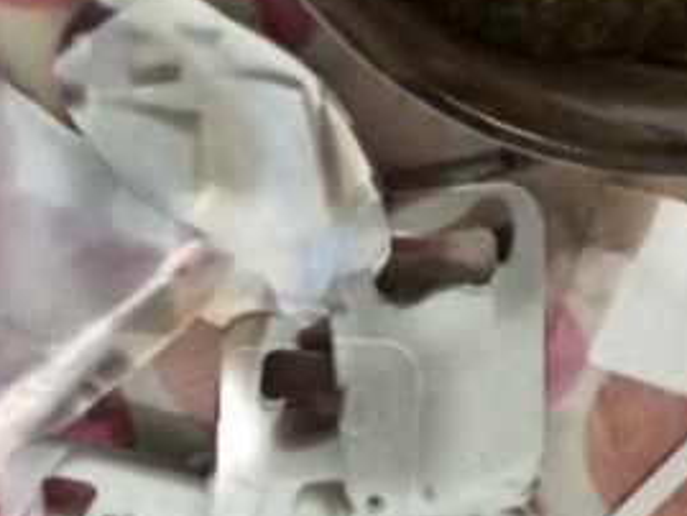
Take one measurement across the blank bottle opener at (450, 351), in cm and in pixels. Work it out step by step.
True span ≈ 4.9 cm
Endpoints: (332, 351), (543, 351)
Apparent span = 543 - 332 = 211 px
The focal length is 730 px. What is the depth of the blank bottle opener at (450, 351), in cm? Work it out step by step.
Distance from the camera = focal length · true span / apparent span = 730 · 4.9 / 211 = 17.0 cm
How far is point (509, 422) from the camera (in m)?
0.174
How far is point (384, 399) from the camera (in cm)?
17.1
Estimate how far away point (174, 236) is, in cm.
15.6
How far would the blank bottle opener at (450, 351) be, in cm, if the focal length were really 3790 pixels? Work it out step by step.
Distance from the camera = focal length · true span / apparent span = 3790 · 4.9 / 211 = 88.0 cm
